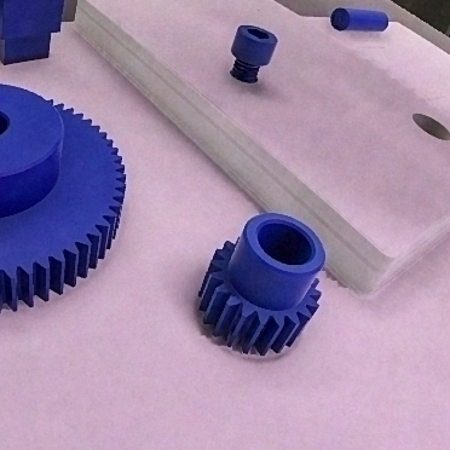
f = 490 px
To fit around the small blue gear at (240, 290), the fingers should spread 2.2 centimeters.
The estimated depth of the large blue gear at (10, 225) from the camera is 8.3 centimeters.
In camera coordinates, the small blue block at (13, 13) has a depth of 12.9 centimeters.
